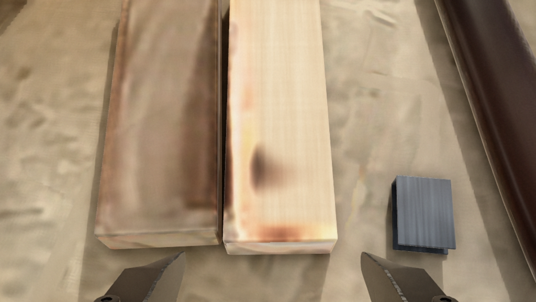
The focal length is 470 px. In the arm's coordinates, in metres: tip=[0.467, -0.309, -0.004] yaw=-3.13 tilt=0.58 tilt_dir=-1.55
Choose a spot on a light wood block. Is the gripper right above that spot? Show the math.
Light wood block: at (278, 190)
Spot straight below the gripper: (272, 271)
Offset right in the picture ≈ 0.003 m
Offset up in the picture ≈ 0.029 m
Picture right, in the arm's axes = (cos(yaw), sin(yaw)) = (cos(-3.13), sin(-3.13)) = (-1.000, -0.012)
Picture up, in the arm's axes = (-sin(yaw), cos(yaw)) = (0.012, -1.000)
Move = offset right × picture right + offset up × picture up = 0.003 × (-1.000, -0.012) + 0.029 × (0.012, -1.000) = (-0.003, -0.029) m
Goal = tip + move = (0.467, -0.309) + (-0.003, -0.029) = (0.464, -0.338) m
Length of the move = √((-0.003)² + (-0.029)²) = 0.029 m
Lined up (within 0.02 m)? 0.029 ≥ 0.02, so no
